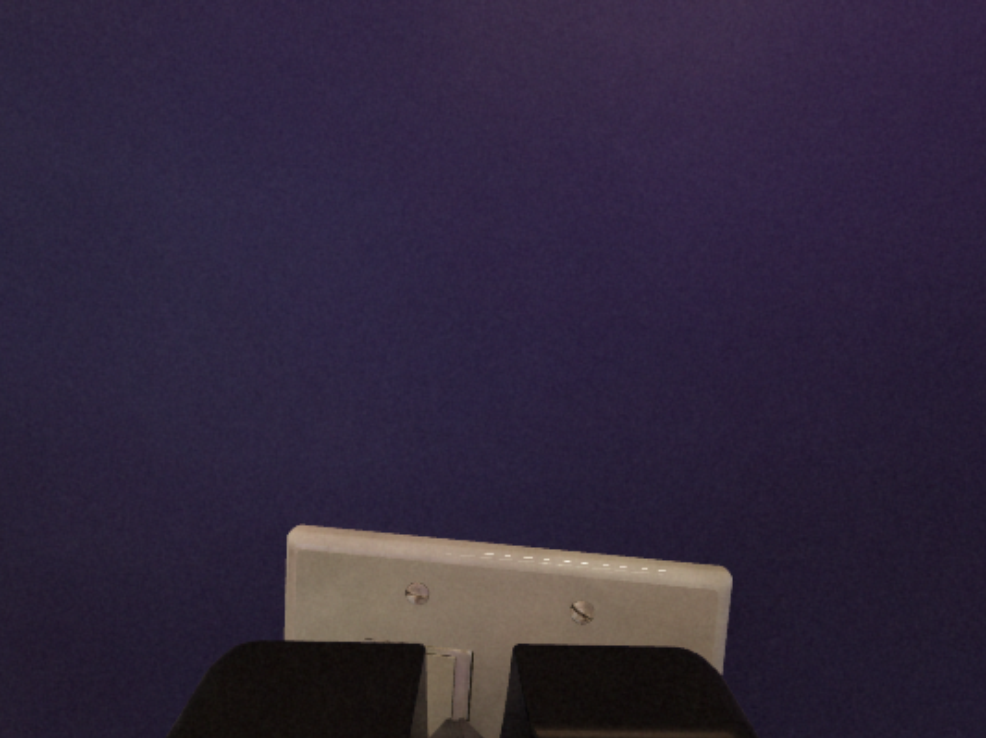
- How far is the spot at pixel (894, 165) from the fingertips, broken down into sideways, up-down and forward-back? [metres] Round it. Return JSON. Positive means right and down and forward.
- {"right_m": 0.11, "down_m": -0.15, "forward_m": 0.02}
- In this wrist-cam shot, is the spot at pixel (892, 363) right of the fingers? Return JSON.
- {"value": true}
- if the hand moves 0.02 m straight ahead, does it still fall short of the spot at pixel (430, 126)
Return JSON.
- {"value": true}
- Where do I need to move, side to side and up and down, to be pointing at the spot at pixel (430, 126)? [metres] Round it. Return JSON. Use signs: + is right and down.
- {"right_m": -0.01, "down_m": -0.16}
